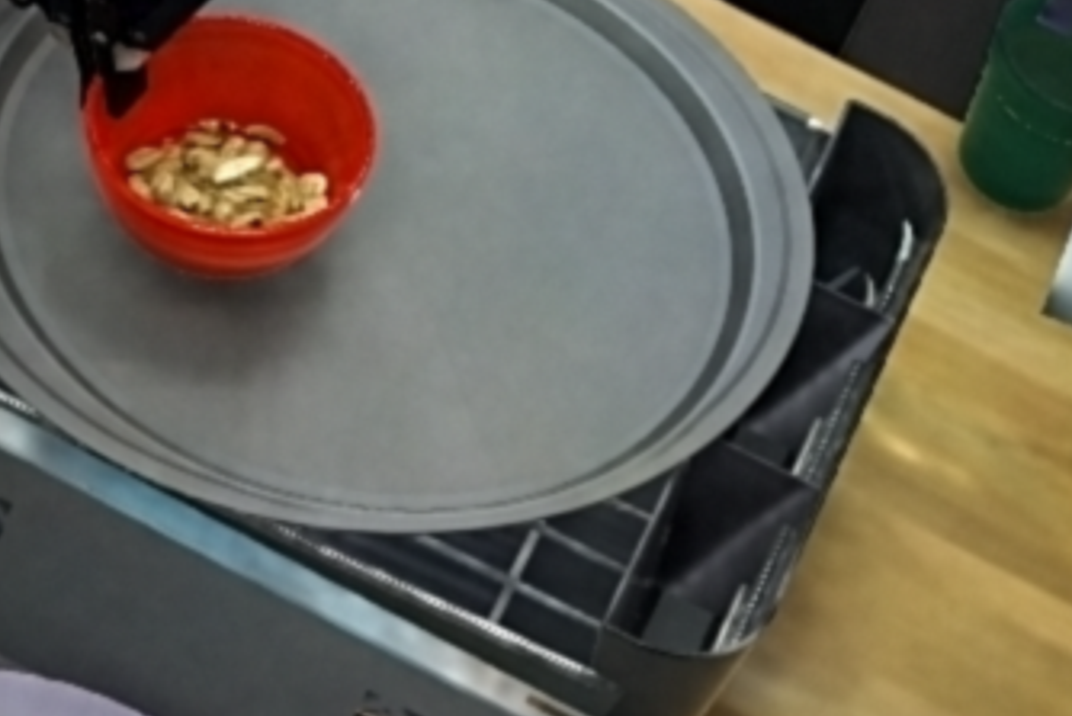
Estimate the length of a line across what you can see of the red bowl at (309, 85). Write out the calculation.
Real size ≈ 11.0 cm
Edges: (112, 218), (352, 73)
Size in the image = sqrt((352 - 112)^2 + (218 - 73)^2) = 280 px
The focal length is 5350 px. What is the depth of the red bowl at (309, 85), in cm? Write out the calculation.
Distance from the camera = focal length * real size / size in the image = 5350 * 11.0 / 280 = 210.2 cm
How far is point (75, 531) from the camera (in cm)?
199.6
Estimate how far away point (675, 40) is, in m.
2.168
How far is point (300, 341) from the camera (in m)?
2.030
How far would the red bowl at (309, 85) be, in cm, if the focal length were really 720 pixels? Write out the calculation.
Distance from the camera = focal length * real size / size in the image = 720 * 11.0 / 280 = 28.3 cm
